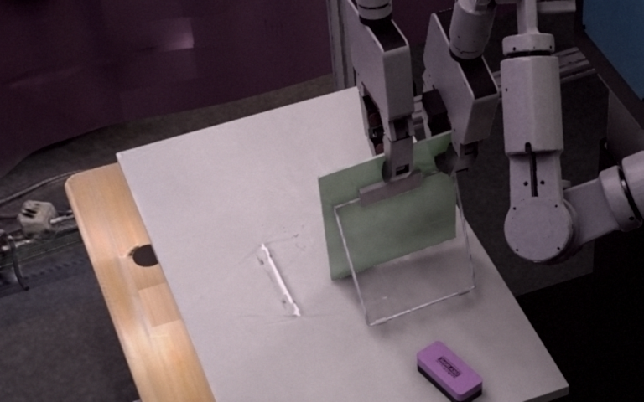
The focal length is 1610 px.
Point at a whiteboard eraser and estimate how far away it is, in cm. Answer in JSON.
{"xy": [438, 370], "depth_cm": 240.4}
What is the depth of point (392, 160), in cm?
231.0
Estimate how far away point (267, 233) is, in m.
2.70
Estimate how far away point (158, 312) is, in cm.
260.7
